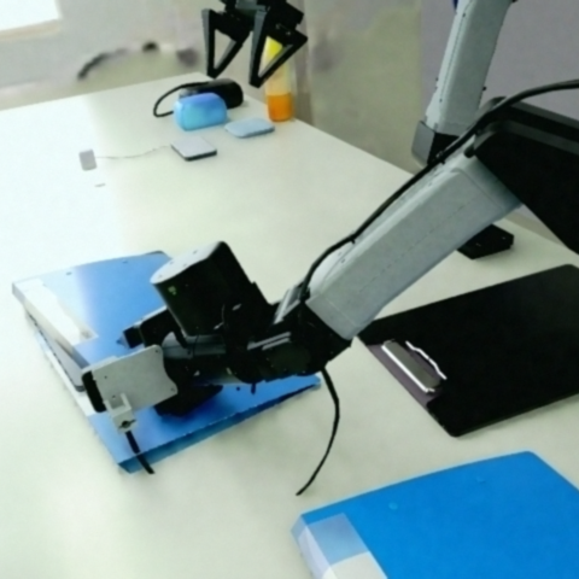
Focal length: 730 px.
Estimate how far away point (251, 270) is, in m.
1.05
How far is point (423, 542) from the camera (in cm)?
55.2
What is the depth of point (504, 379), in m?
0.74
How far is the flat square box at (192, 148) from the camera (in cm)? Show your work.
True size ~ 8.1 cm
Edges: (176, 152), (212, 144)
Apparent size = sqrt((212 - 176)**2 + (152 - 144)**2) = 37 px
Depth = focal length * true size / apparent size = 730 * 8.1 / 37 = 159.8 cm
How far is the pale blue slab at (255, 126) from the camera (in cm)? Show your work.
True size ~ 10.2 cm
Edges: (228, 132), (271, 123)
Apparent size = sqrt((271 - 228)**2 + (132 - 123)**2) = 44 px
Depth = focal length * true size / apparent size = 730 * 10.2 / 44 = 169.2 cm
